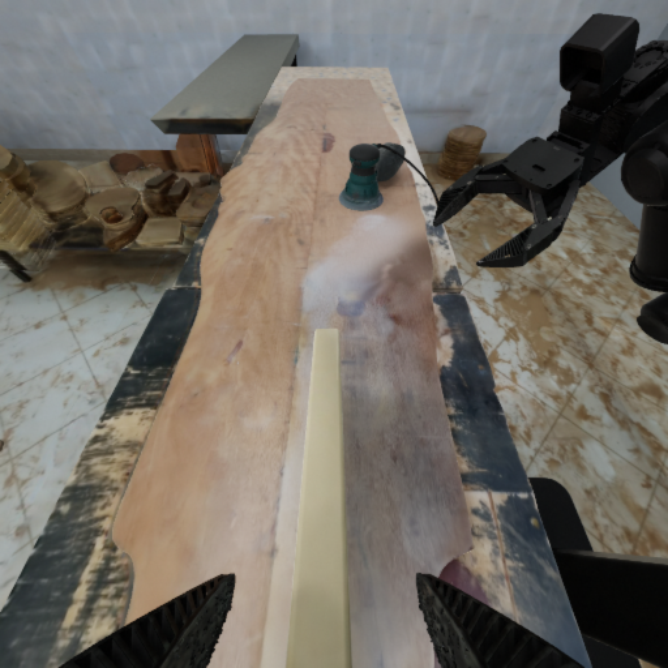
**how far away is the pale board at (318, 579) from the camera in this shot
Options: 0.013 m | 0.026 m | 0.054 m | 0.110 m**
0.110 m

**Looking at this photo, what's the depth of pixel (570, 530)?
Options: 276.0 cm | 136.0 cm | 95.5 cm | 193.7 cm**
95.5 cm

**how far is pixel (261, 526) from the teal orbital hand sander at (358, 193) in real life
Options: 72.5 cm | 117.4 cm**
72.5 cm

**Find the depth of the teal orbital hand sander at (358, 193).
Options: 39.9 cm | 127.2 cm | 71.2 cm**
71.2 cm

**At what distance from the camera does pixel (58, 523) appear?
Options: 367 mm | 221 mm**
367 mm

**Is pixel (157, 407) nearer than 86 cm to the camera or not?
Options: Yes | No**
Yes

